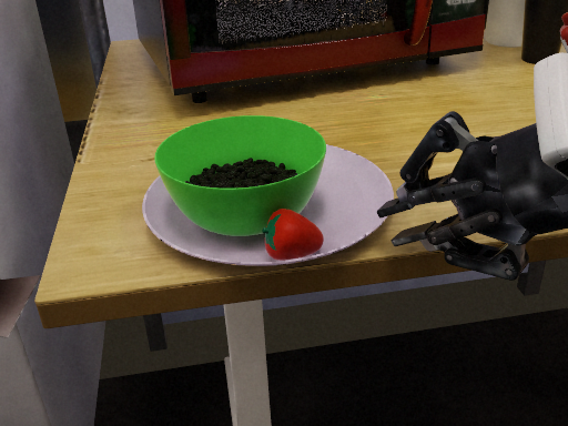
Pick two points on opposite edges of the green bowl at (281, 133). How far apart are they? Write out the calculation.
Real size ≈ 13.8 cm
Edge pixels: (159, 175), (319, 175)
Size in the image = 319 - 159 = 160 px
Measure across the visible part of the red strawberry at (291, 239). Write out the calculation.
Real size ≈ 4.6 cm
Edge pixels: (267, 223), (312, 253)
Size in the image = sqrt((312 - 267)^2 + (253 - 223)^2) = 54 px
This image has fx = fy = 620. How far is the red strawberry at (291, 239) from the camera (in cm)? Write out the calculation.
Depth = focal length * real size / size in the image = 620 * 4.6 / 54 = 52.8 cm
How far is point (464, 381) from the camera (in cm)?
147.2
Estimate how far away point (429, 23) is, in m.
0.890
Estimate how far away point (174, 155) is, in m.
0.604
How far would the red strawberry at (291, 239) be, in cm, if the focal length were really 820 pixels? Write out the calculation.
Depth = focal length * real size / size in the image = 820 * 4.6 / 54 = 69.9 cm
